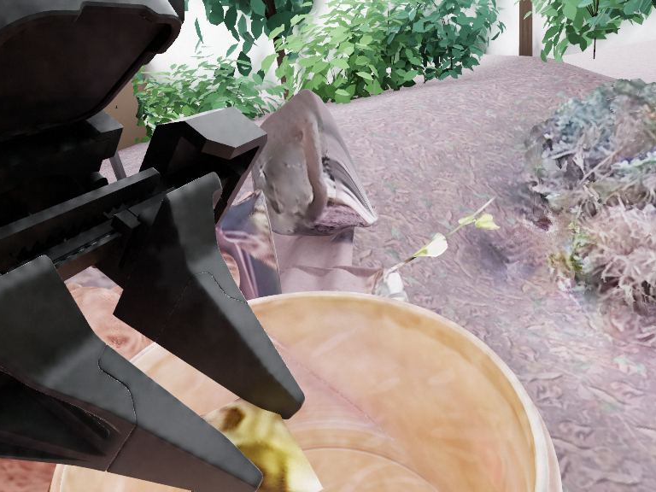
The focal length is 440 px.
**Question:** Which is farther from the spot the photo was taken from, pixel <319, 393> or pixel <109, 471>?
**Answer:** Pixel <319, 393>

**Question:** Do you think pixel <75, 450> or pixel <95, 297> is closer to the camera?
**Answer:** Pixel <75, 450>

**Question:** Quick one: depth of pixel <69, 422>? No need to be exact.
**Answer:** 0.11 metres

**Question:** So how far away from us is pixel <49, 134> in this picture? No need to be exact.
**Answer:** 0.12 metres

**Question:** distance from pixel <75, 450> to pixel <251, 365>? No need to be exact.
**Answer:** 0.05 metres

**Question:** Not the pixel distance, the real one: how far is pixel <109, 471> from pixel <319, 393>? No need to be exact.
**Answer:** 0.18 metres

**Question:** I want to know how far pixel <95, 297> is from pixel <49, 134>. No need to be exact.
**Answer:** 0.21 metres

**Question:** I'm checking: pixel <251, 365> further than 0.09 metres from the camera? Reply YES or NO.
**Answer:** YES

